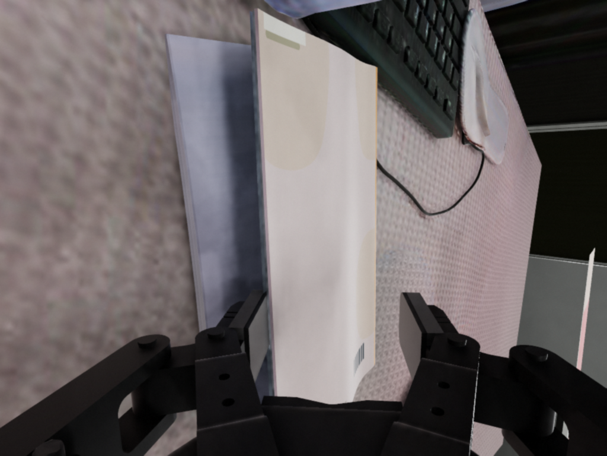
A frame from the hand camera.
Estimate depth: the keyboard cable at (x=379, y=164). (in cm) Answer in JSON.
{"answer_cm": 28}
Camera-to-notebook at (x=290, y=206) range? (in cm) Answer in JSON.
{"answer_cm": 16}
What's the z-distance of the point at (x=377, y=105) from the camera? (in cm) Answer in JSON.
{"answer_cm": 28}
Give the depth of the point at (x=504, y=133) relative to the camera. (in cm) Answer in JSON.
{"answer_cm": 53}
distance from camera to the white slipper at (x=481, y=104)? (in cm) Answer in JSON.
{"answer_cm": 41}
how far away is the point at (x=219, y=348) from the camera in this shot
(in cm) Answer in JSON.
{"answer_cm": 10}
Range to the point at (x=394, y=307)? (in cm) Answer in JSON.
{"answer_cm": 33}
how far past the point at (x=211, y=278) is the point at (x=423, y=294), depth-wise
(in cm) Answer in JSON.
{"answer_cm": 21}
